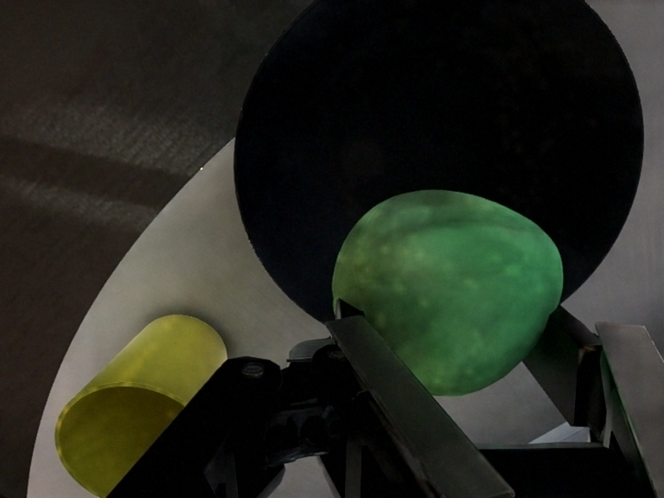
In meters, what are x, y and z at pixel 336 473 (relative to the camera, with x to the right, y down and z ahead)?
(0.001, 0.048, 0.117)

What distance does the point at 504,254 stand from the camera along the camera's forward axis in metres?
0.137

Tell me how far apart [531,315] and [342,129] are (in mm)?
170

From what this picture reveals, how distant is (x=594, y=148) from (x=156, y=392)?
27.8 centimetres

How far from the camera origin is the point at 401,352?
0.145 meters

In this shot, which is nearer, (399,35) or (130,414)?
(399,35)

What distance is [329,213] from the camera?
296 millimetres

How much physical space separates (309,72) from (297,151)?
40 millimetres

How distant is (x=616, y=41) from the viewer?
209 millimetres

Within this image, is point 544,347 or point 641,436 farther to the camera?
point 544,347

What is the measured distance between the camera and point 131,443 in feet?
1.001

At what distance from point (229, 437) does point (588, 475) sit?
60 millimetres

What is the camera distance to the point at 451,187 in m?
0.296

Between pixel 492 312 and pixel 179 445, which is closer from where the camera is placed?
pixel 179 445

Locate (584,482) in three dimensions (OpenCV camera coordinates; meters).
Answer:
(0.040, 0.037, 0.087)

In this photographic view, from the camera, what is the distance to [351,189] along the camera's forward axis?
0.976 ft

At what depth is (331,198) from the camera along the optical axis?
11.64 inches
